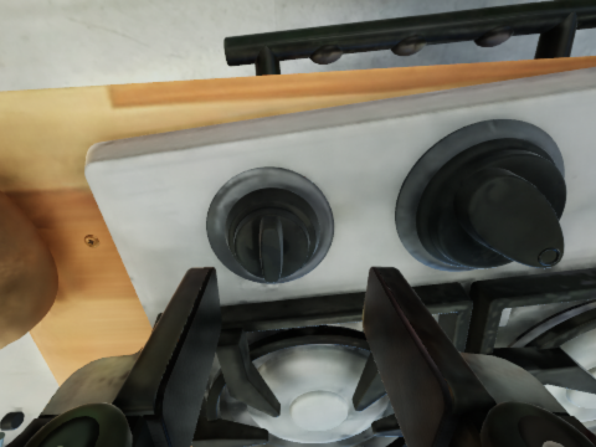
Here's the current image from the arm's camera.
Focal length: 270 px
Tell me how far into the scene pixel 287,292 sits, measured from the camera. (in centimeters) 12.1 centimeters
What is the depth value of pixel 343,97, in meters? 0.105 meters
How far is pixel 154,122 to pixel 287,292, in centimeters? 9.0 centimeters
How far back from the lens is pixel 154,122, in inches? 4.1 inches
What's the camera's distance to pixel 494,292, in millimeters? 115 millimeters
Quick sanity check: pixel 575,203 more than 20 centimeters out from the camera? no
